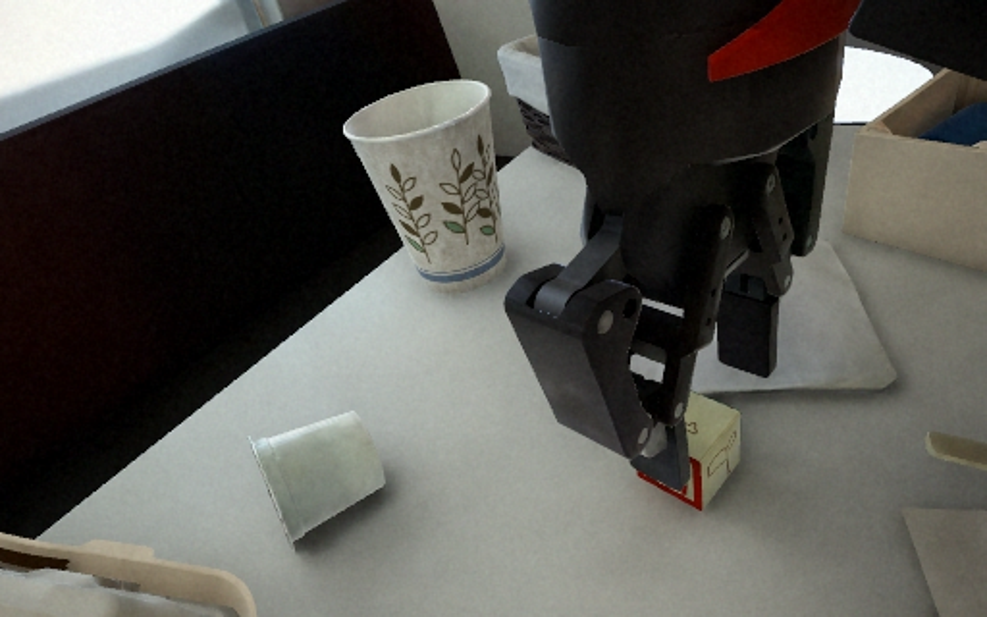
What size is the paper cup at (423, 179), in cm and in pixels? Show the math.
Physical span ≈ 13.1 cm
Opposite edges: (415, 87), (433, 291)
Span in pixels = √((433 − 415)² + (291 − 87)²) = 205 px
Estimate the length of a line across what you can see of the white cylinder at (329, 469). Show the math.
Physical span ≈ 4.6 cm
Opposite edges: (269, 493), (377, 451)
Span in pixels = √((377 − 269)² + (493 − 451)²) = 116 px
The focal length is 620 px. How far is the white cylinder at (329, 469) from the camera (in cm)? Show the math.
Depth = focal length × physical span ÷ span in pixels = 620 × 4.6 ÷ 116 = 24.6 cm
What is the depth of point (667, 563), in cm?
22.6
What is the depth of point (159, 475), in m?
0.325
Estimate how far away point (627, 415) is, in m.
0.165
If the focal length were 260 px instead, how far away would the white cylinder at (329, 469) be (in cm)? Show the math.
Depth = focal length × physical span ÷ span in pixels = 260 × 4.6 ÷ 116 = 10.3 cm
